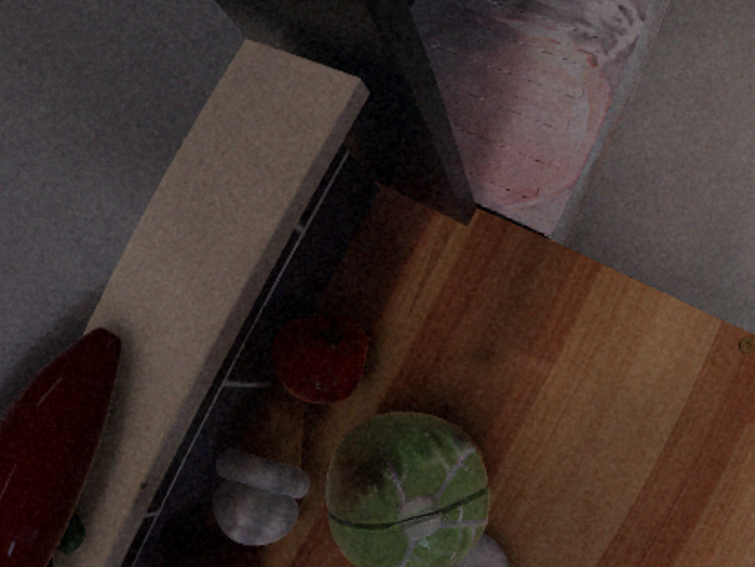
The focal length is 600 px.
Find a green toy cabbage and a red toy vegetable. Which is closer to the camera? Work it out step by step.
Green toy cabbage: pixel (441, 544), depth ~ 18.0 cm
Red toy vegetable: pixel (314, 357), depth ~ 22.7 cm
Comparison: 18.0 < 22.7
Answer: green toy cabbage
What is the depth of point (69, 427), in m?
0.12
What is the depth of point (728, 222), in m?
0.36
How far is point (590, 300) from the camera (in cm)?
24.2
